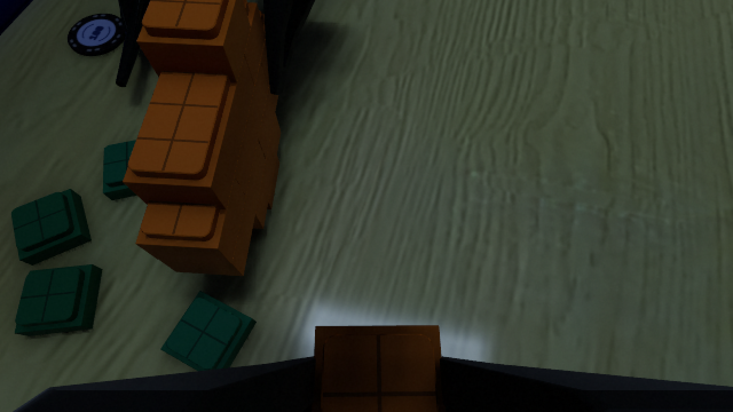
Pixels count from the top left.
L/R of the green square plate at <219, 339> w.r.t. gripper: Left
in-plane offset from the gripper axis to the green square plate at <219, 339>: 7.2 cm to the left, then 2.0 cm down
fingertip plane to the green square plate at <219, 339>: 8.0 cm
